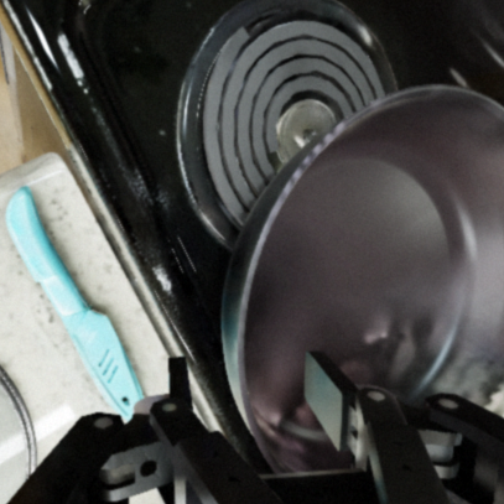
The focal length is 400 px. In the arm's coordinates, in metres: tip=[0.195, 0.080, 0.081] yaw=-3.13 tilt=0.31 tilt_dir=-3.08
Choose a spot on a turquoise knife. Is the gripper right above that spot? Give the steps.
Turquoise knife: at (25, 242)
Going straight down, the gripper lands at: (170, 312)
Error right in the picture ≈ -0.083 m
Error up in the picture ≈ 0.045 m
Picture right, in the arm's axes = (cos(yaw), sin(yaw)) = (cos(-3.13), sin(-3.13)) = (-1.000, -0.012)
Picture up, in the arm's axes = (-sin(yaw), cos(yaw)) = (0.012, -1.000)
Move = error right · picture right + error up · picture up = -0.083 · (-1.000, -0.012) + 0.045 · (0.012, -1.000) = (0.084, -0.044) m
Goal = tip + move = (0.195, 0.080) + (0.084, -0.044) = (0.279, 0.036) m
Length of the move = √(0.084² + (-0.044)²) = 0.095 m
Lined up (within 0.02 m)? 0.095 ≥ 0.02, so no
